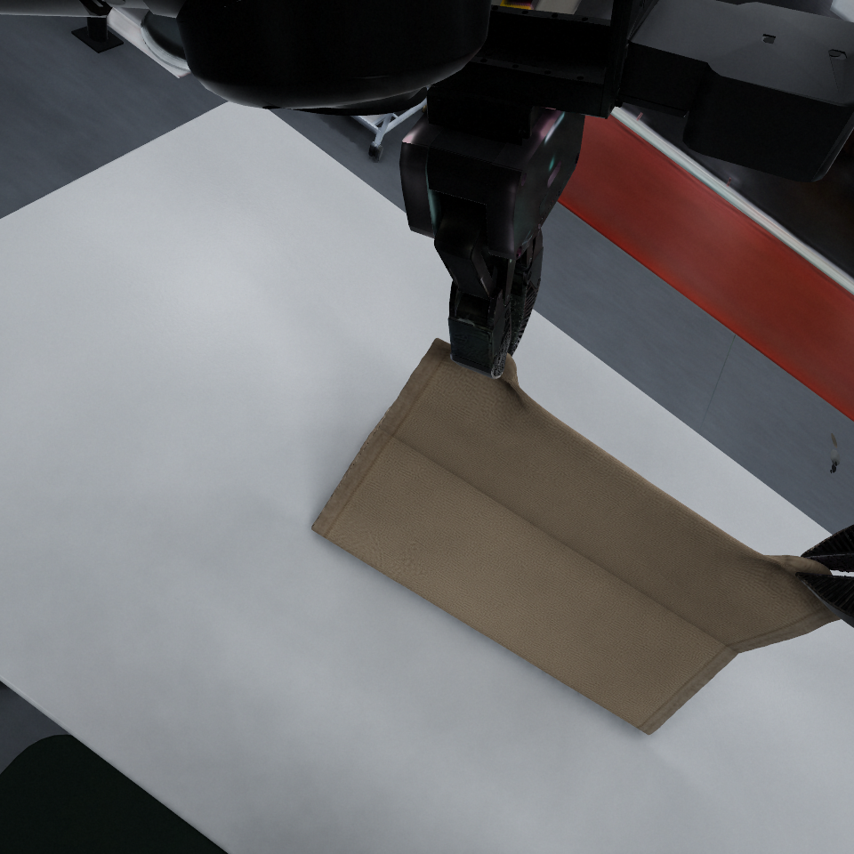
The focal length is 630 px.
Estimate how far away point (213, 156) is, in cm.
68.2
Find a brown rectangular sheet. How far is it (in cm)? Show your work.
Position in the image: (594, 578)
Edges: (379, 422), (745, 651)
Size in the image = √((745 - 379)² + (651 - 422)²) = 432 px
Actual size ≈ 33.8 cm
Depth = focal length × actual size / size in the image = 630 × 33.8 / 432 = 49.3 cm
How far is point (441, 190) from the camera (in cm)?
26.0
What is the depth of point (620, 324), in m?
2.092
